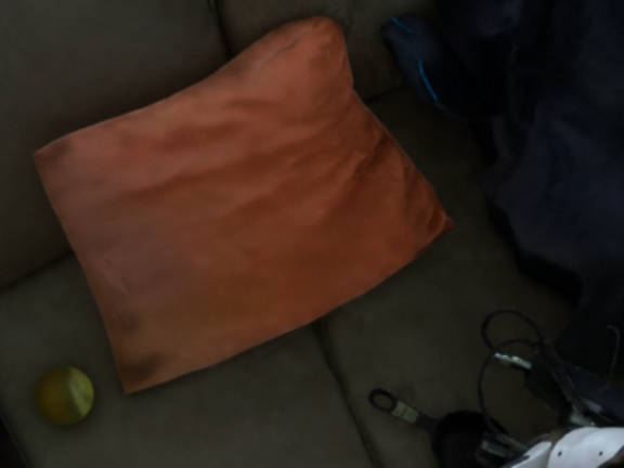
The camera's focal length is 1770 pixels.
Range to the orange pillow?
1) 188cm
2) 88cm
1
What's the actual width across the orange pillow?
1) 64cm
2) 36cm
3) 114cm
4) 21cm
2
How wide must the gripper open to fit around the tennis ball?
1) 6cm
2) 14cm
1
